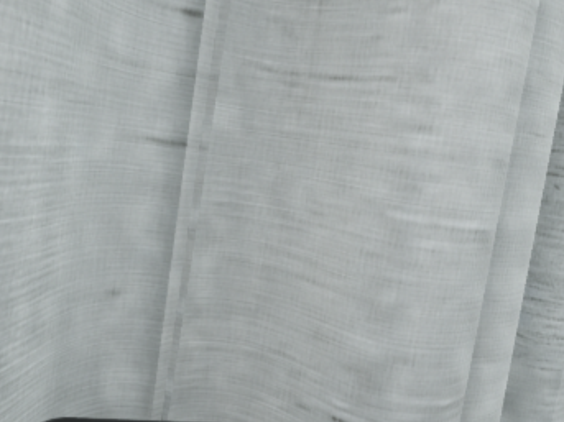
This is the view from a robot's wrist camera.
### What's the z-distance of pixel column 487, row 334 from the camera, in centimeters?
I'd say 15.3 cm.

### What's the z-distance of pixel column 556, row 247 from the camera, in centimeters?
I'd say 21.8 cm.

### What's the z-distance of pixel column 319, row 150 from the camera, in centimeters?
I'd say 13.7 cm.

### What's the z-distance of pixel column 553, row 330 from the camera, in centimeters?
I'd say 22.4 cm.

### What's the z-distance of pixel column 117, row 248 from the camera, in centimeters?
I'd say 13.5 cm.

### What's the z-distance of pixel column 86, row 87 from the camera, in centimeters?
I'd say 11.3 cm.

